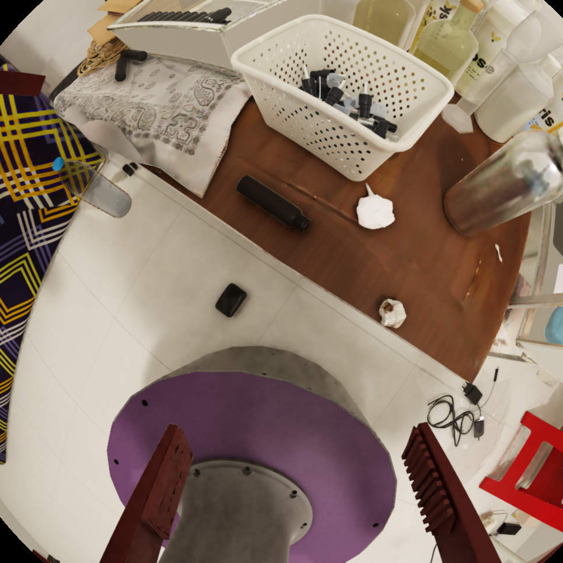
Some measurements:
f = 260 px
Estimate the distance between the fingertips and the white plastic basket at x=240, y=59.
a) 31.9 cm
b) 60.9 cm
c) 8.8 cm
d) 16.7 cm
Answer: a) 31.9 cm
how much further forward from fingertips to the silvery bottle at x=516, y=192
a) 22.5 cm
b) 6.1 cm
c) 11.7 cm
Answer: c) 11.7 cm
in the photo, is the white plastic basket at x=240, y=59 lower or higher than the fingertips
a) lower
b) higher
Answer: b) higher
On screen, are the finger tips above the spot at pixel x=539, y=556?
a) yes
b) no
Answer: a) yes
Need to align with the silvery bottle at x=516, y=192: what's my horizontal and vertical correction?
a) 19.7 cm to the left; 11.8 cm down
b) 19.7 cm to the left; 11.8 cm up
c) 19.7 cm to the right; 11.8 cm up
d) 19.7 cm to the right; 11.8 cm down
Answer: c) 19.7 cm to the right; 11.8 cm up
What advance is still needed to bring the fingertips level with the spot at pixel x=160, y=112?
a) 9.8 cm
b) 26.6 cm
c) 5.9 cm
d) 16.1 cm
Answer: b) 26.6 cm
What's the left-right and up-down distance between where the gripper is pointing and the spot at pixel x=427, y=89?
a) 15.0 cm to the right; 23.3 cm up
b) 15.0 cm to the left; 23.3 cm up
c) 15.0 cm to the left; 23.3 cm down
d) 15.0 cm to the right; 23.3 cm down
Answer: a) 15.0 cm to the right; 23.3 cm up
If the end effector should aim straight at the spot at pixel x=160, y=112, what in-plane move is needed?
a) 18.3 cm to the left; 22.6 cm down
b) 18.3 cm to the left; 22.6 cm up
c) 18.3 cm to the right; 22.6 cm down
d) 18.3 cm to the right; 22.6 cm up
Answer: b) 18.3 cm to the left; 22.6 cm up
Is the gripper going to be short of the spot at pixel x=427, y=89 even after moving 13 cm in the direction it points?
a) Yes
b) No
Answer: a) Yes
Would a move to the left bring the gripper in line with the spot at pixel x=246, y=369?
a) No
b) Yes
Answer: b) Yes
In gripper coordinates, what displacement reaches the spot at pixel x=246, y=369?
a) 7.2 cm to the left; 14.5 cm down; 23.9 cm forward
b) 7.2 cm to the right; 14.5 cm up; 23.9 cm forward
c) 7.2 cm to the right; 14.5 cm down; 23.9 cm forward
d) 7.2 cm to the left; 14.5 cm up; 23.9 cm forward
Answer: a) 7.2 cm to the left; 14.5 cm down; 23.9 cm forward
